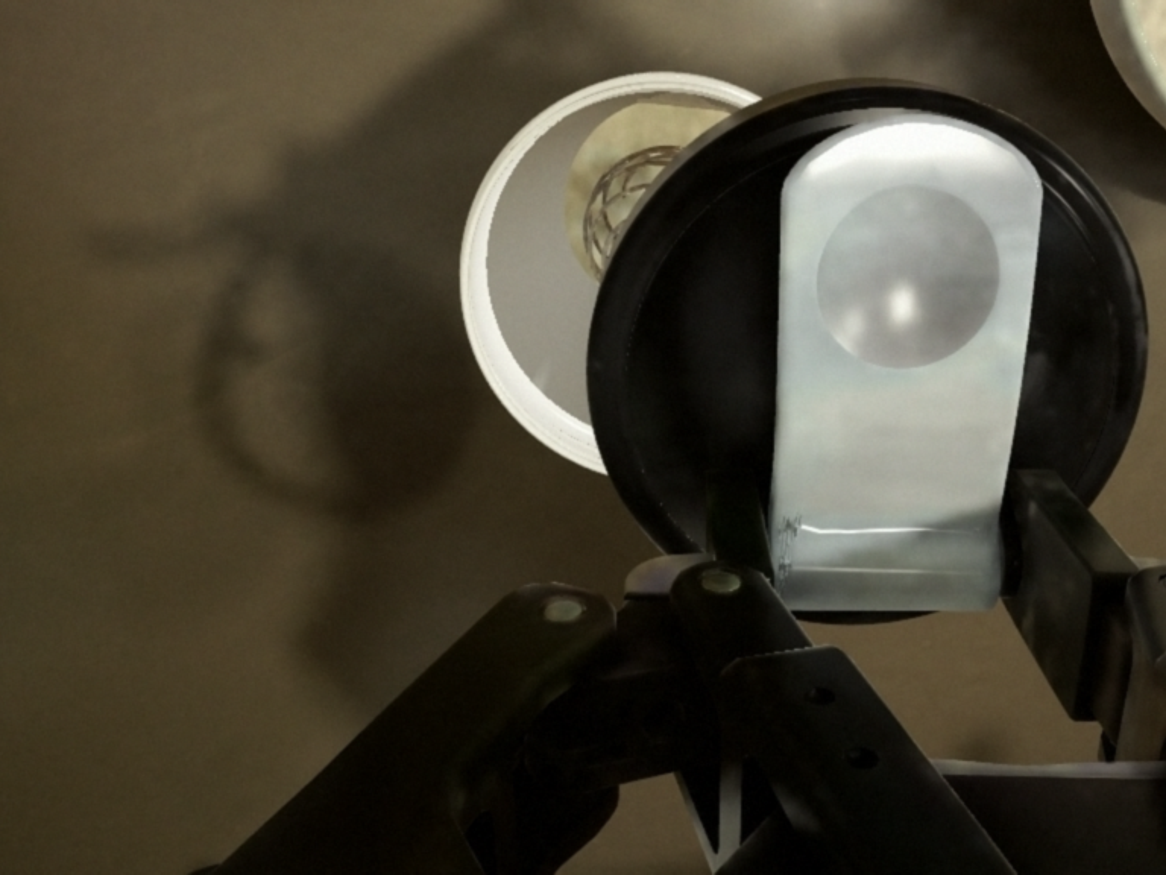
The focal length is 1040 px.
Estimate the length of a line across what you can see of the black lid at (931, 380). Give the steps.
Real size ≈ 9.3 cm
Opposite edges: (620, 227), (1113, 470)
Apparent size = √((1113 - 620)² + (470 - 227)²) = 550 px
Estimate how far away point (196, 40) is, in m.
0.337
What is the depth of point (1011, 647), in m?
0.407
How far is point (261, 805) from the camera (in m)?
0.447
